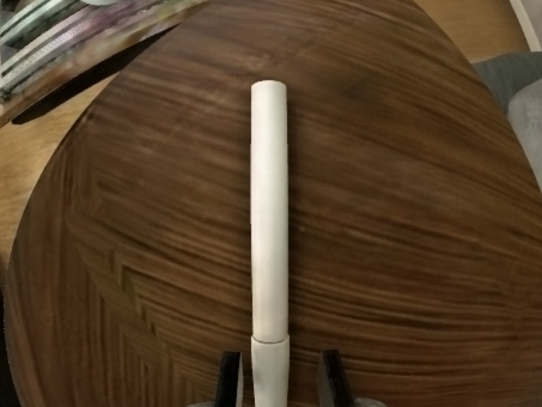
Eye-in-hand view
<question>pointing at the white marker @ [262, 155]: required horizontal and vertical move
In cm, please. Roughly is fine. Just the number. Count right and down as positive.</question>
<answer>(-1, -8)</answer>
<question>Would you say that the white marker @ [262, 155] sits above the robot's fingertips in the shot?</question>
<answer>yes</answer>
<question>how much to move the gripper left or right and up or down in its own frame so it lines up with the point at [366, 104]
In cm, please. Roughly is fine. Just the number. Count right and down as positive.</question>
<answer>(4, -10)</answer>
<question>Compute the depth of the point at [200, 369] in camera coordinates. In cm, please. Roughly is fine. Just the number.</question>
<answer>11</answer>
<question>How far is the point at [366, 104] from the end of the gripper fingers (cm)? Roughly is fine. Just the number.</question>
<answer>12</answer>
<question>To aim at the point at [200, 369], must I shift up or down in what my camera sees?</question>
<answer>down</answer>
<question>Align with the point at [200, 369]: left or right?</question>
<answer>left</answer>
